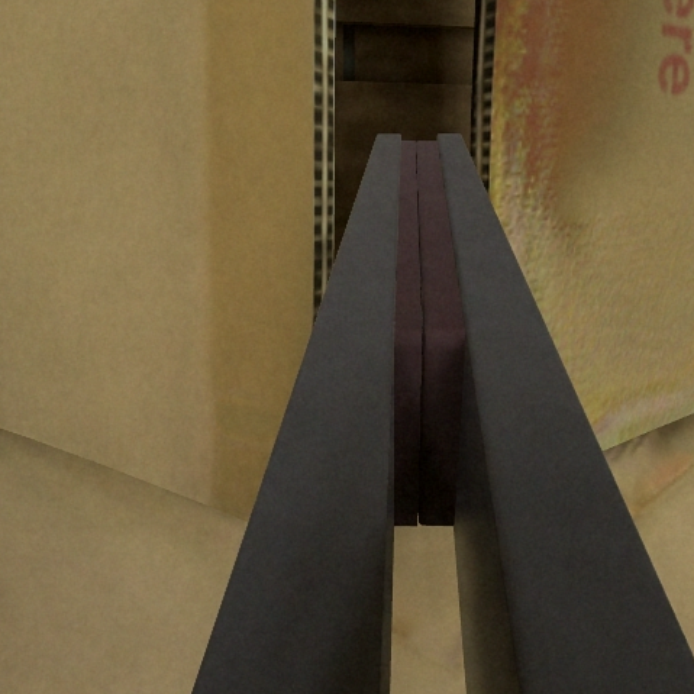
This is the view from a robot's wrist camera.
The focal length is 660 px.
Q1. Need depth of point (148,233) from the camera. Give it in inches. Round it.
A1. 7

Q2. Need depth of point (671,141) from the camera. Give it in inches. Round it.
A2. 8

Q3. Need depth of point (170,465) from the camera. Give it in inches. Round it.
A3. 7

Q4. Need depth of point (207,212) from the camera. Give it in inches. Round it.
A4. 6

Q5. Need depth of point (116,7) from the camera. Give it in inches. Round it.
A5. 6

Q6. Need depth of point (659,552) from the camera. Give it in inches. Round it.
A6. 9

